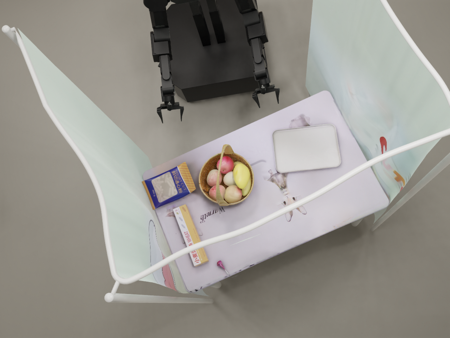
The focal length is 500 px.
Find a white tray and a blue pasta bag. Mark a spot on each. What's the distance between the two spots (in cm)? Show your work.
White tray: pixel (287, 157), depth ≈ 236.9 cm
Blue pasta bag: pixel (168, 191), depth ≈ 234.5 cm
Difference across the image ≈ 58.0 cm
Depth difference = 236.9 - 234.5 = 2.4 cm
Straight-line distance = √(difference across the image² + depth difference²) = √(58.0² + 2.4²) = 58.0 cm
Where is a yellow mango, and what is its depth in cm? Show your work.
Position in the image: (240, 180)
Edge pixels: (241, 163), (241, 188)
Apparent span = 188 - 163 = 25 px
Actual span ≈ 11.7 cm
Distance = focal length · actual span / apparent span = 500 · 11.7 / 25 = 234.0 cm
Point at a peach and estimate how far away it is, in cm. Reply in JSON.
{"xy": [233, 191], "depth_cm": 227.2}
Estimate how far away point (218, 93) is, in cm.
321.2
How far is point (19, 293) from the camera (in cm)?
312.8
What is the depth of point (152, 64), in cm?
342.5
